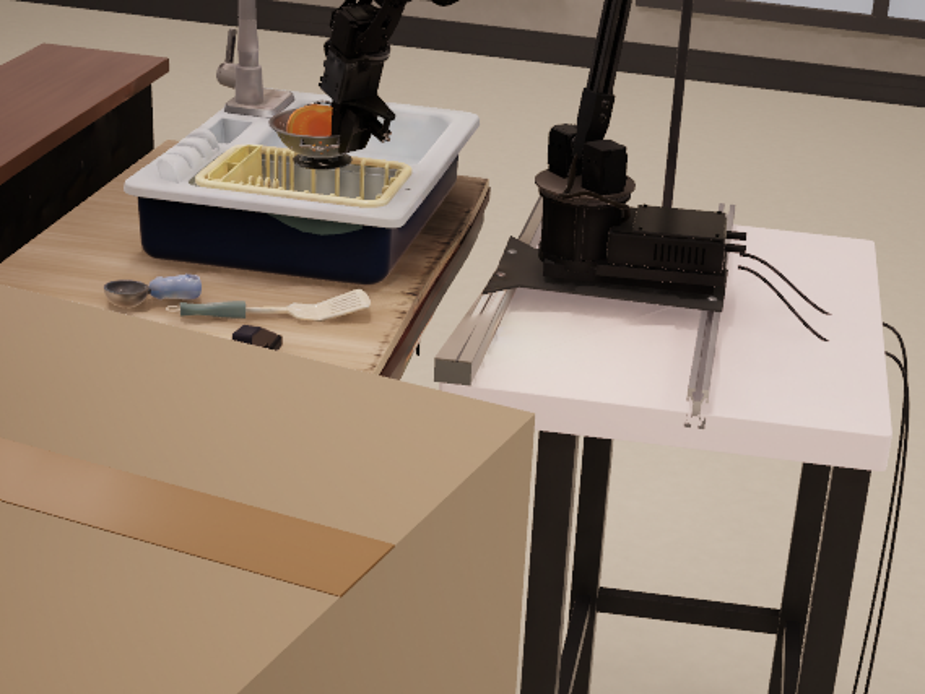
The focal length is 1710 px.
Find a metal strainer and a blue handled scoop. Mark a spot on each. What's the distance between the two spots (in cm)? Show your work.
Metal strainer: pixel (293, 140), depth ~ 162.9 cm
Blue handled scoop: pixel (160, 286), depth ~ 156.0 cm
Offset across the image ~ 18.3 cm
Depth offset = 162.9 - 156.0 = 6.9 cm
Total distance = sqrt(offset across the image**2 + depth offset**2) = sqrt(18.3**2 + 6.9**2) = 19.6 cm
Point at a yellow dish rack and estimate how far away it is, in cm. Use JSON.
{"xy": [228, 169], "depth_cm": 168.0}
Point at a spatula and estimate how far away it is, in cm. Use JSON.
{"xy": [312, 311], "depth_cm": 158.1}
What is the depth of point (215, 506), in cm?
74.5
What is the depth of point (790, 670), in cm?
215.2
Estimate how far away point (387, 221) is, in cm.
159.0
